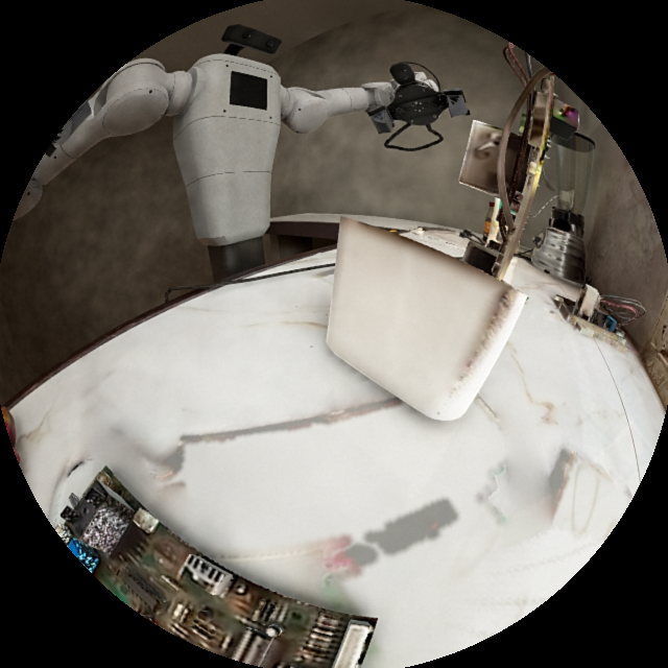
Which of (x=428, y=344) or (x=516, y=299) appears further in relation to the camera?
(x=428, y=344)

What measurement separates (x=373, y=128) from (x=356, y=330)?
4.950ft

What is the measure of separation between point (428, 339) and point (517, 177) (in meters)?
0.086

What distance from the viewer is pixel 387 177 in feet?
3.707

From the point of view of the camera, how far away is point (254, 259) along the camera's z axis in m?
0.475

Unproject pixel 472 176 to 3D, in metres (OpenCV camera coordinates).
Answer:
(0.079, -0.089, 0.097)

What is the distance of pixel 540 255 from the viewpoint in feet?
1.401

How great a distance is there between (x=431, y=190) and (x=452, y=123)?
0.418 m

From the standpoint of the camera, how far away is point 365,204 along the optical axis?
1.301m

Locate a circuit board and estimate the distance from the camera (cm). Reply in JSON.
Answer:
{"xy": [505, 171], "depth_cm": 8.3}

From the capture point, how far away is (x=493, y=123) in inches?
24.24

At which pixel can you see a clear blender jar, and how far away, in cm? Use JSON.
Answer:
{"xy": [564, 200], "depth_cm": 32.0}

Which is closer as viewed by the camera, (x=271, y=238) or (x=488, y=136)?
(x=488, y=136)

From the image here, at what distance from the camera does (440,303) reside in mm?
86

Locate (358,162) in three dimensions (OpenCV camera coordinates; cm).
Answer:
(15.2, -106.1, 117.9)

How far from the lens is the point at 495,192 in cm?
9.3

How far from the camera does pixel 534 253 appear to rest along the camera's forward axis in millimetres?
453

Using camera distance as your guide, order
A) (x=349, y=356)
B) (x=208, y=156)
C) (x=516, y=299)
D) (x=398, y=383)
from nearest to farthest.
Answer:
1. (x=516, y=299)
2. (x=398, y=383)
3. (x=349, y=356)
4. (x=208, y=156)

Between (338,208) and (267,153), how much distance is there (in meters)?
1.186

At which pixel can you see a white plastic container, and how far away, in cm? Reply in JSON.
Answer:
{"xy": [414, 348], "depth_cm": 10.2}
